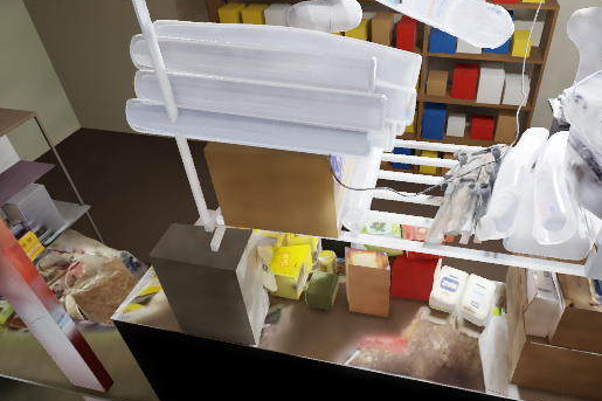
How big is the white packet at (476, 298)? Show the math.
True size ≈ 16.8 cm
Edges: (469, 321), (483, 278)
Size in the image = √((483 − 469)² + (321 − 278)²) = 45 px
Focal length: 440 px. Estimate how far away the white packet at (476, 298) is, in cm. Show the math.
Depth = focal length × true size / size in the image = 440 × 16.8 / 45 = 164.3 cm
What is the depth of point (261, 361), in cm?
155.7
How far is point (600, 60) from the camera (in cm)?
140.5
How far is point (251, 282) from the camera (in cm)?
142.2
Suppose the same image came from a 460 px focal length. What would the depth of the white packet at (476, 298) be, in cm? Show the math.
Depth = focal length × true size / size in the image = 460 × 16.8 / 45 = 171.7 cm
